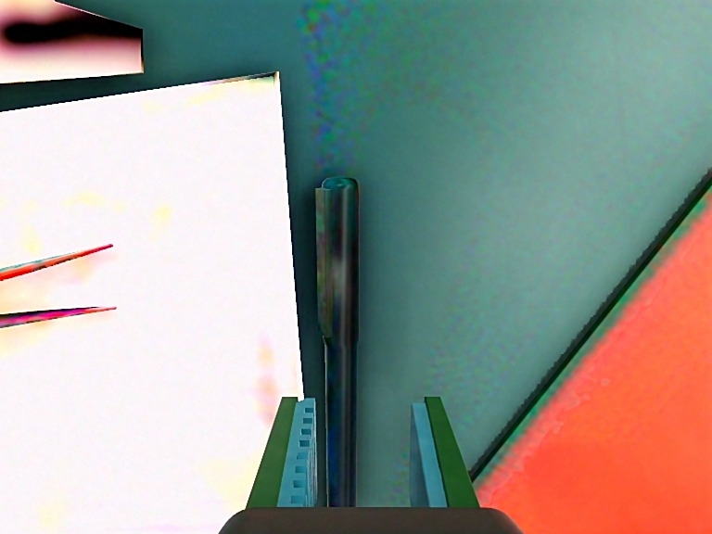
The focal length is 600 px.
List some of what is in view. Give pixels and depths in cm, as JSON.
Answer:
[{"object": "tweezers", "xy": [9, 322], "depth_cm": 14.1}, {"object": "black pen", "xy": [340, 315], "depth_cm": 14.5}]

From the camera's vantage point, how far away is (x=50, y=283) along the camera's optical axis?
144 millimetres

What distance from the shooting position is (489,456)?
165 mm

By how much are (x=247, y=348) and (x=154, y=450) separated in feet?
0.13

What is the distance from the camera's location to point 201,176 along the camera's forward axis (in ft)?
0.45

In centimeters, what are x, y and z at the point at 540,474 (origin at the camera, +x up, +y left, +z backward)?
(-5.7, -5.1, -16.5)

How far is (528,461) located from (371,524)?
0.439ft

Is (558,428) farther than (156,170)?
Yes

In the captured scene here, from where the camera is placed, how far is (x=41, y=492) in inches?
6.35

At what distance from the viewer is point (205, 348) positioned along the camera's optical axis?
0.488 ft

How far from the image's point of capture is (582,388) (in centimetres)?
15.8

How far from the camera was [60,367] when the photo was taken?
0.15 metres

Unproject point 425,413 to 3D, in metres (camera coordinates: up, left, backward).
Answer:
(-0.031, -0.015, -0.127)

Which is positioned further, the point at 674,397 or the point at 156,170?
the point at 674,397

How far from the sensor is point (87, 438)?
0.513 feet

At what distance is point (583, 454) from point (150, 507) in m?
0.12

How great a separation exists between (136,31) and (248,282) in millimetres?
60

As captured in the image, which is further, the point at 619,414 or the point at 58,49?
the point at 619,414
